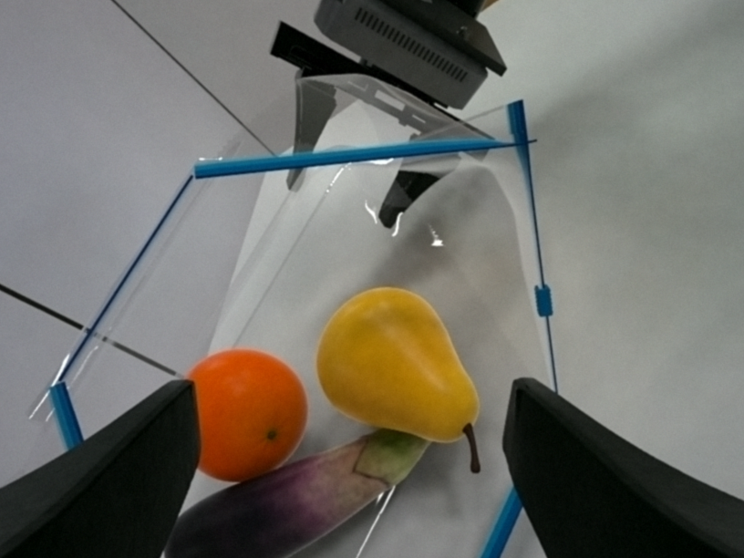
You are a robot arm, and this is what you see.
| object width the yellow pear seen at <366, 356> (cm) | 7.9 |
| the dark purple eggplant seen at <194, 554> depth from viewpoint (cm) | 23.8 |
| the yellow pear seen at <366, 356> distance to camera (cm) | 21.1 |
